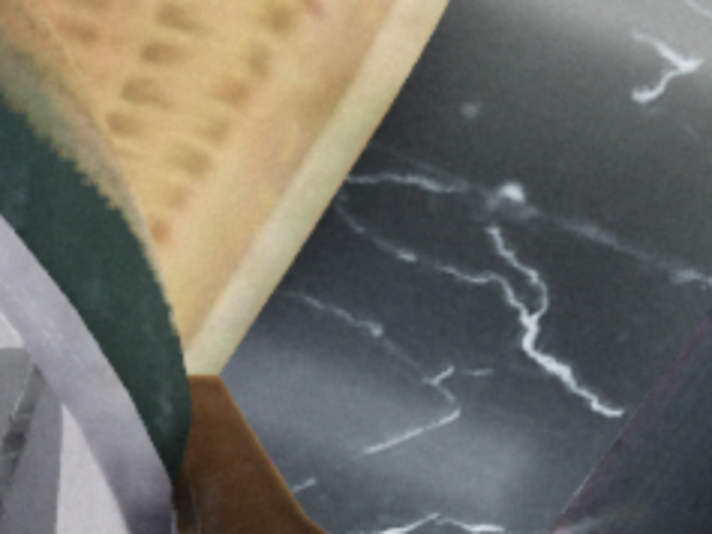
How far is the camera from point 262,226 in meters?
0.244

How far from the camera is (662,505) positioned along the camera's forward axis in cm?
30.8

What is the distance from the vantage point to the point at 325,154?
0.236m

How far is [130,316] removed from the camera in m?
0.115

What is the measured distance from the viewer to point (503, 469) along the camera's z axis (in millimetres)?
290

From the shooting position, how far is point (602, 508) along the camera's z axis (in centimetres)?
30.9

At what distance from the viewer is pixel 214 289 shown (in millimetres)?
253

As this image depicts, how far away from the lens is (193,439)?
12.4cm

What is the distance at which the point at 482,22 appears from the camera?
242 millimetres
